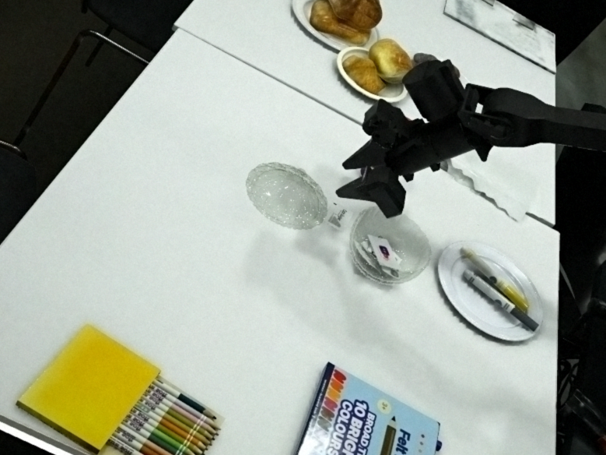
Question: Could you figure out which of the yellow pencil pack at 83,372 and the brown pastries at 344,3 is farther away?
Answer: The brown pastries.

